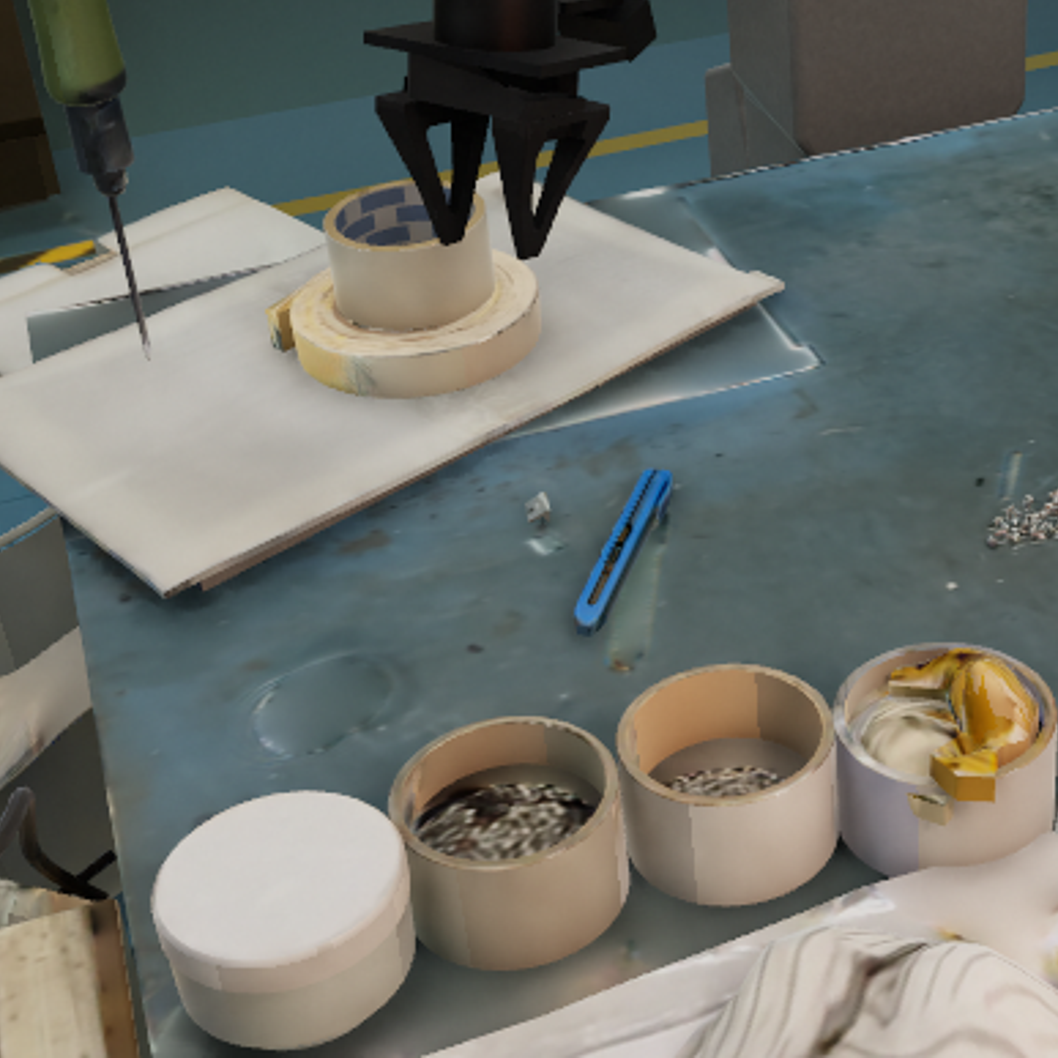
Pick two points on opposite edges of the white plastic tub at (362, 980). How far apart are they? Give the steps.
Physical span: about 7.9 cm
Opposite edges: (191, 1018), (412, 957)
Span in the image = sqrt((412 - 191)^2 + (1018 - 957)^2) = 229 px
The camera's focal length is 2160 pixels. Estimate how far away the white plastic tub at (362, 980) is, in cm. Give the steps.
Distance = focal length * physical span / span in the image = 2160 * 7.9 / 229 = 74.5 cm
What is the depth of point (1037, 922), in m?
0.803
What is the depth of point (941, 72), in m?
1.575
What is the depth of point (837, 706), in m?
0.853
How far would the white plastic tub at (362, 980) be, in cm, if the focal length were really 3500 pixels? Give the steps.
Distance = focal length * physical span / span in the image = 3500 * 7.9 / 229 = 120.7 cm
